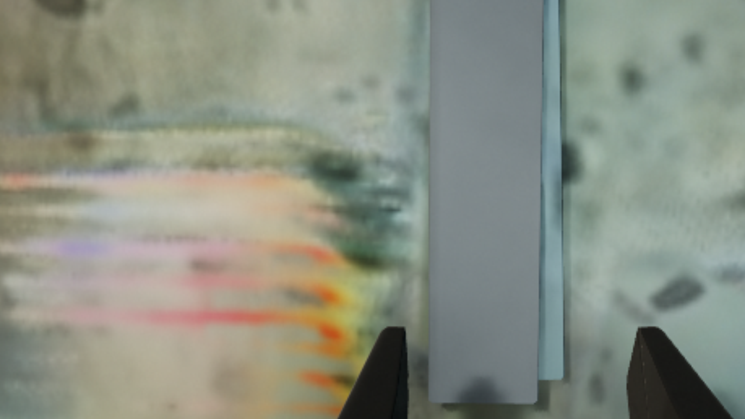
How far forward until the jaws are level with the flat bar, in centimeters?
Only counting the approach direction, the flat bar is forward of the fingertip plane by 3 cm.
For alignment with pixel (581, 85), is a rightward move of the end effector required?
yes
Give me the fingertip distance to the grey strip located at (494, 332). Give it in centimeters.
The separation between the fingertips and the grey strip measures 2 cm.
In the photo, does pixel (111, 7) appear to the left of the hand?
yes
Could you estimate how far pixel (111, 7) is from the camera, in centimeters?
Pixel (111, 7) lies at roughly 14 cm from the camera.
